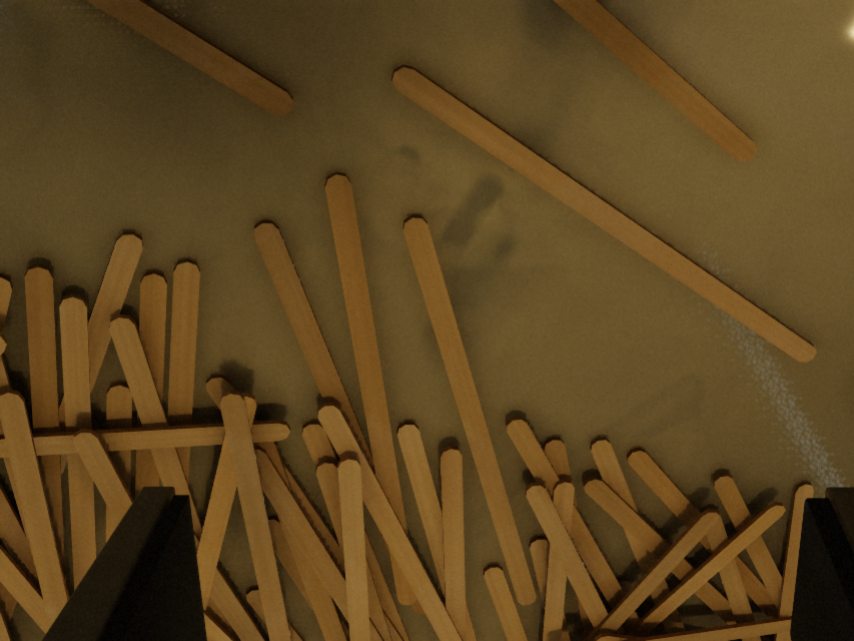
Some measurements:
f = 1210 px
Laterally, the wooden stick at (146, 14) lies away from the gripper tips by 68 mm to the left.
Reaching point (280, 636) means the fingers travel 62 mm to the left, 115 mm down and 132 mm forward.
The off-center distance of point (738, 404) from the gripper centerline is 62 mm to the right.
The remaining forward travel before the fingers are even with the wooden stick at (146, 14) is 97 mm.
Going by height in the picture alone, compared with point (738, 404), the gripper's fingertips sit lower.
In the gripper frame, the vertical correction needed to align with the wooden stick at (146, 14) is 58 mm up.
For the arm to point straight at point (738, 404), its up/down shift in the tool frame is 53 mm down.
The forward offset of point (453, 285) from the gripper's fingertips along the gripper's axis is 126 mm.
